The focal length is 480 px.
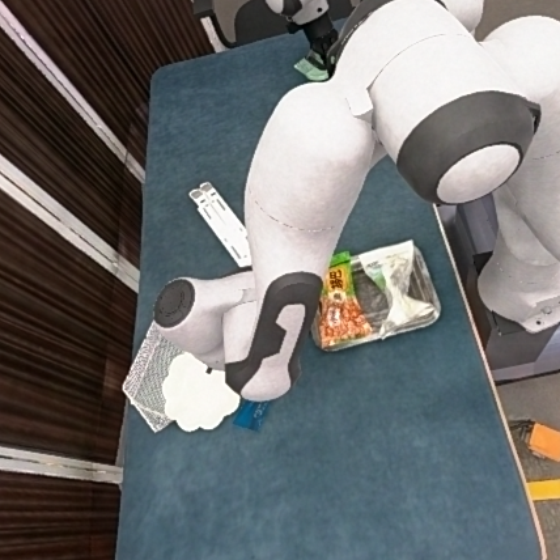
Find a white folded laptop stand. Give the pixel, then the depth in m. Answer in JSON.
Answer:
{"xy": [233, 236], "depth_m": 1.122}

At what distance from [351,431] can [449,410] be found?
7.06 inches

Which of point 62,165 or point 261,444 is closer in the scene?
point 261,444

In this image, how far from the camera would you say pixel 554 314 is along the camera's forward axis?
2.814 ft

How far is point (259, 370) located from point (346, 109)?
0.335 metres

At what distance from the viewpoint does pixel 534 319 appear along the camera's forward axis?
2.833 feet

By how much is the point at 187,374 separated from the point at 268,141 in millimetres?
708

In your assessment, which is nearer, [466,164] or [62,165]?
[466,164]

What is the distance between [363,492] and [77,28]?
166.1 centimetres

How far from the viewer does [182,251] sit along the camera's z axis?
116.4 centimetres

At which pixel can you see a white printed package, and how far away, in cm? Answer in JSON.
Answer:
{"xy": [395, 274], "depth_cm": 94.5}

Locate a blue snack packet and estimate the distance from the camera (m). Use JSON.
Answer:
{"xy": [246, 418], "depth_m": 0.946}

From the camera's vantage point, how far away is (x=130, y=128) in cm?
197.9

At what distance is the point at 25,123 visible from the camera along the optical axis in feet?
4.667

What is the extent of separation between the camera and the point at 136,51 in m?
1.812

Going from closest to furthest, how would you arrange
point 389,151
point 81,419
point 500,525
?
point 389,151 → point 500,525 → point 81,419

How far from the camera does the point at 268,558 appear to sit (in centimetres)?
84.6

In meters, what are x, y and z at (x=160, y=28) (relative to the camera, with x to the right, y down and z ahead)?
(-0.463, -0.979, 1.825)

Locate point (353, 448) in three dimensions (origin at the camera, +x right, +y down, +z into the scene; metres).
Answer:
(0.134, 0.297, 0.876)

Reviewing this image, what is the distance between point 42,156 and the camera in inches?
57.55
